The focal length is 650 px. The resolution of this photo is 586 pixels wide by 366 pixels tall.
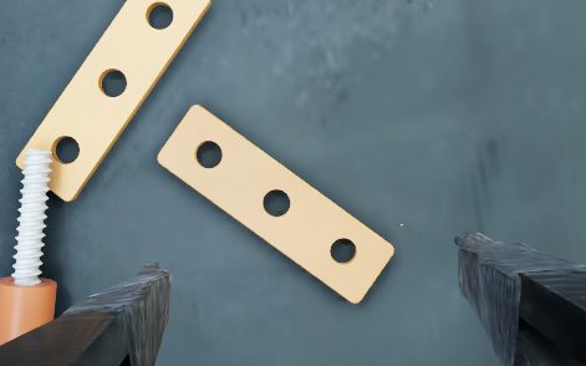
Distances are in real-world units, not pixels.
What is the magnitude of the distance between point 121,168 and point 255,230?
0.219 ft

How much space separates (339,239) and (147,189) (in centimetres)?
8.8

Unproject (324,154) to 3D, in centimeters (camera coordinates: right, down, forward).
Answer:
(1.4, -1.2, 29.0)

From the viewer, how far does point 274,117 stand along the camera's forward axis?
0.290 meters

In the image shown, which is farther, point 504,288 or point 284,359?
point 284,359

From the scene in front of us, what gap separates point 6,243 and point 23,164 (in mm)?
37

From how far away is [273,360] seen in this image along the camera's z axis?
292 mm

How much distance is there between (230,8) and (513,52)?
4.99 inches

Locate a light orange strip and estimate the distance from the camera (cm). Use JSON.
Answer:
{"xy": [306, 223], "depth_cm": 28.4}

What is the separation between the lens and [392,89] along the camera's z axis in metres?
0.290

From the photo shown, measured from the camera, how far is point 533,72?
28.9cm

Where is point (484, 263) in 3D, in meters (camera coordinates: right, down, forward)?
(0.038, 0.016, 0.129)

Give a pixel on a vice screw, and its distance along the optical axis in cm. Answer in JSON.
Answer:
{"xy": [34, 296], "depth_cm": 26.9}

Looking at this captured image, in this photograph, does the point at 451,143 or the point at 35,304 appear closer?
the point at 35,304

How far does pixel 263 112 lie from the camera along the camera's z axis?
290 mm

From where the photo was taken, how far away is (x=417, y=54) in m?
0.289

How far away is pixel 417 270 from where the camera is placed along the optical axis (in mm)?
291

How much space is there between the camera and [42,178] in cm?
27.4
